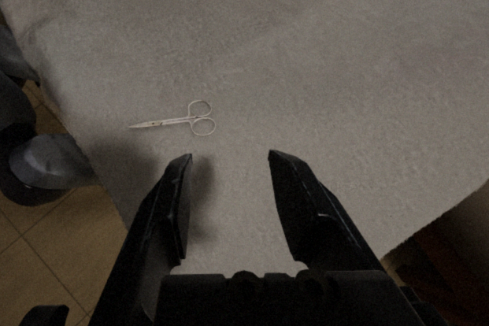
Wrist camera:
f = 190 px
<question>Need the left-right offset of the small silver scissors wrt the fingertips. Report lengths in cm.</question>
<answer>6.7 centimetres to the left</answer>
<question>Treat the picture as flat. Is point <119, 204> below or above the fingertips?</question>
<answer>below</answer>
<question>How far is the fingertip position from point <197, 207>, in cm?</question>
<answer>8.1 centimetres</answer>
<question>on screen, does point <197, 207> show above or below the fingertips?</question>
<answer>below</answer>
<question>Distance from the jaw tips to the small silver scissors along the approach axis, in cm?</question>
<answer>8.5 centimetres</answer>
